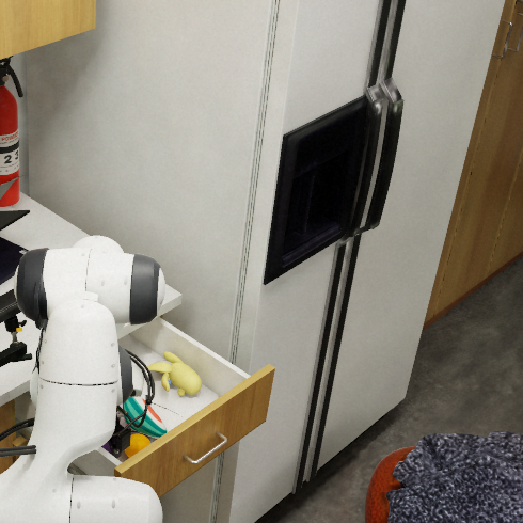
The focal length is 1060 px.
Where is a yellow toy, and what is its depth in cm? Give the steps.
Position in the image: (188, 379)
Edges: (160, 360), (194, 394)
Size in pixels = √((194 - 160)² + (394 - 360)²) = 48 px
True size ≈ 10.8 cm
Distance = focal length × true size / size in pixels = 1060 × 10.8 / 48 = 238.5 cm
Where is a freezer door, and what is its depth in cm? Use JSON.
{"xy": [319, 70], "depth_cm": 207.3}
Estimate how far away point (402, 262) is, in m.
2.807
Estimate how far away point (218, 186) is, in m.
2.250
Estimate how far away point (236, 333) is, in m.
2.417
